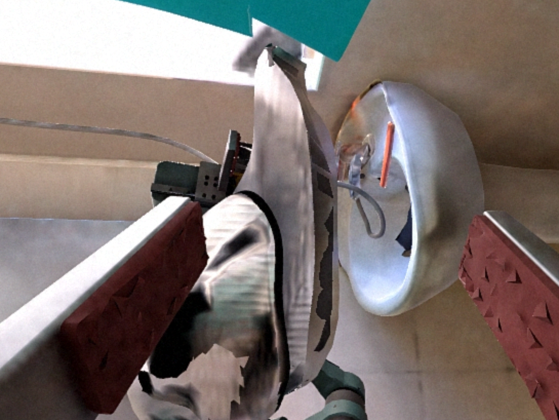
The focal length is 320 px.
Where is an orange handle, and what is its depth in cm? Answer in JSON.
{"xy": [390, 132], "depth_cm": 59.4}
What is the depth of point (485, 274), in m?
0.064
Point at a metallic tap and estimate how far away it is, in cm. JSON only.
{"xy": [364, 153], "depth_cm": 73.2}
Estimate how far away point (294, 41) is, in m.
0.636
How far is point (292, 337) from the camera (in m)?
0.160
